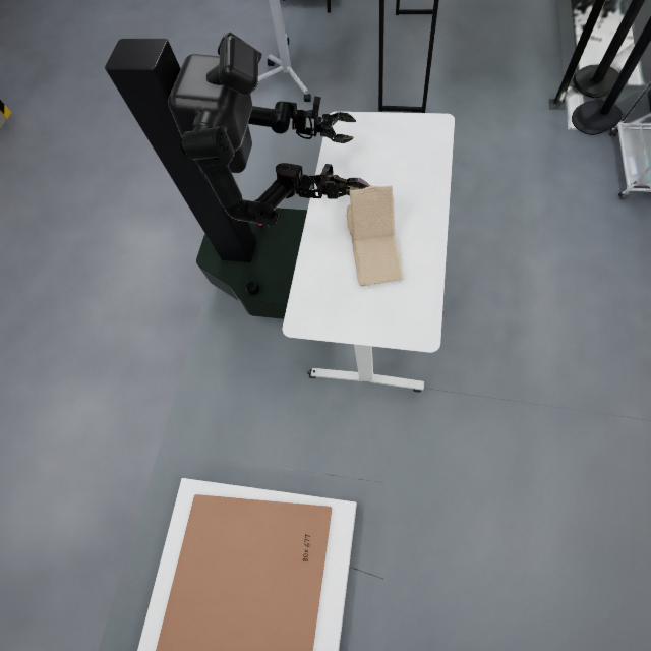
How distant is the rack at pixel (640, 177) from the surface at (144, 73), in metres? Roughly is fine.
Answer: 2.6
Distance of the surface at (464, 162) from the lens, in metres? Roughly is fine.
Answer: 3.0
ok so the tan towel at pixel (366, 231) and the rack at pixel (640, 177), which one is further away from the camera in this shot
Answer: rack
Estimate the real-world distance between the tan towel at pixel (366, 231) and the white box at pixel (333, 600). I need it in metres. Roughly is fine.
Answer: 1.6
Could you estimate how far the white box at pixel (333, 600) is from the camera, in metres? Roughly is fine.
Answer: 1.9
